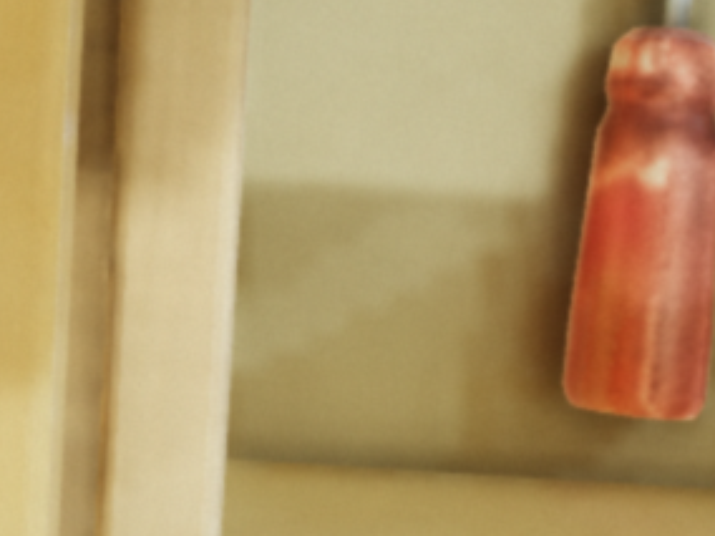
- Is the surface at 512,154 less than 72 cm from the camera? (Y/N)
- Y.
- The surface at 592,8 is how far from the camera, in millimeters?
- 432 mm.
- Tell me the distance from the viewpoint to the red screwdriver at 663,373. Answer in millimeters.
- 407 mm.
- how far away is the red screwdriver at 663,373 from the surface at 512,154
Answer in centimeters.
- 6.5 cm.
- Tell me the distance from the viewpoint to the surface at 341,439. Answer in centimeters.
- 43.8 cm.
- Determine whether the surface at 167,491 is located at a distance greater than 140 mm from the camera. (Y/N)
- Y.
